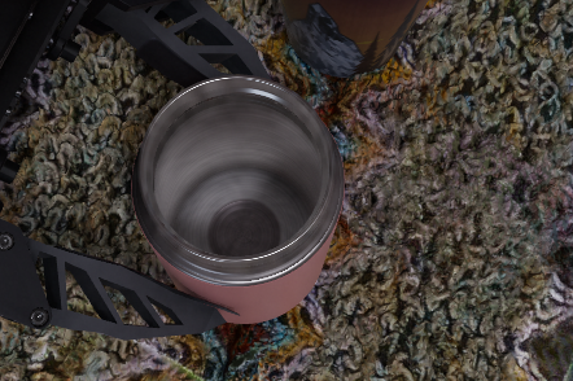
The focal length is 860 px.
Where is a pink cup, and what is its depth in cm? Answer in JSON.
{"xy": [266, 161], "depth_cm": 34.0}
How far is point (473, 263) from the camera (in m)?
0.37
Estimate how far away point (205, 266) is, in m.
0.26
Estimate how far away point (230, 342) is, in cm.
35.8
